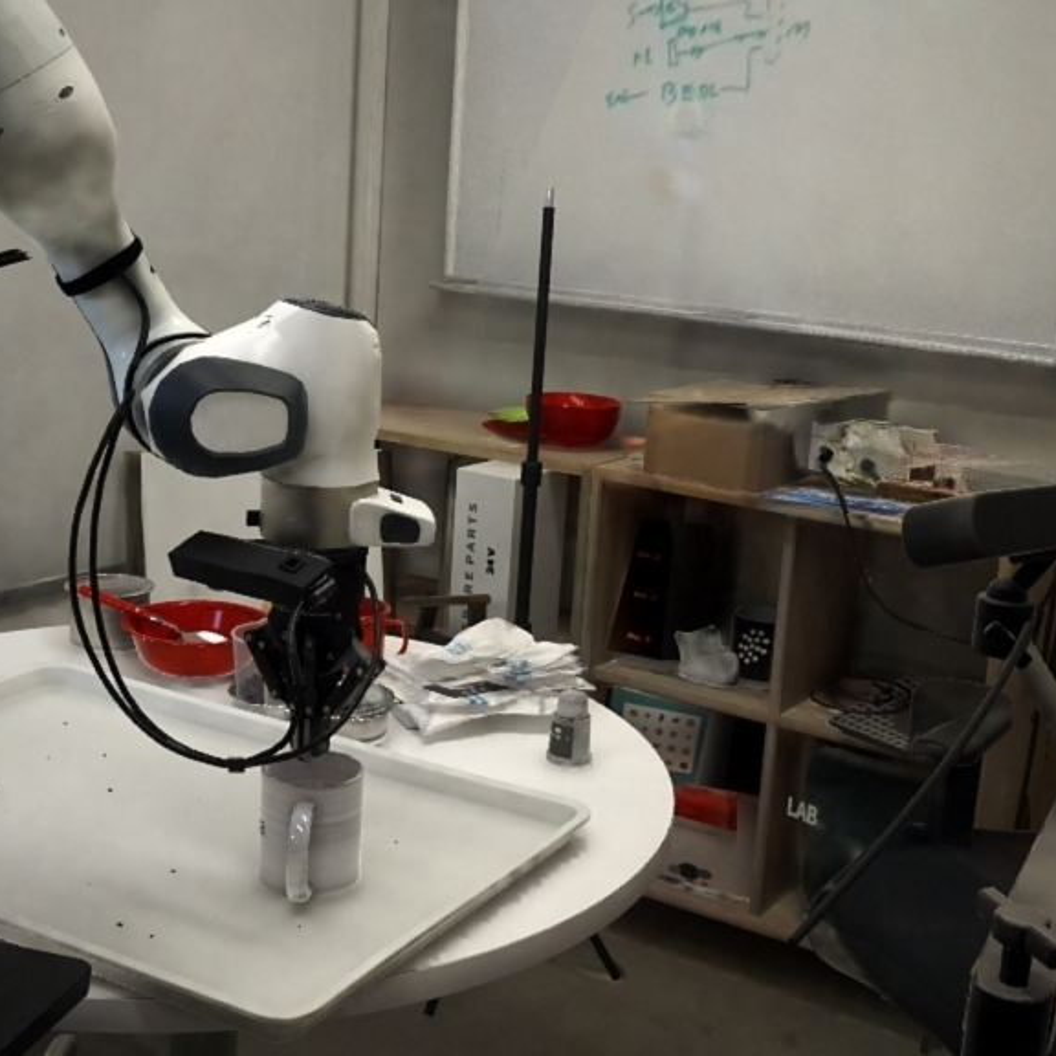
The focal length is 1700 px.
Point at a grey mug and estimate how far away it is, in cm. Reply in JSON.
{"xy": [319, 807], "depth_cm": 130.5}
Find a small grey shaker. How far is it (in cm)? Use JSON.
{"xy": [574, 747], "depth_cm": 164.6}
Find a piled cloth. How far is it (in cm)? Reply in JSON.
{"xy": [530, 657], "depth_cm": 177.6}
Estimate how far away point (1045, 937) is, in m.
0.532
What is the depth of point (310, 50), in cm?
301.8
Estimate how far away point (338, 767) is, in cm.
137.5
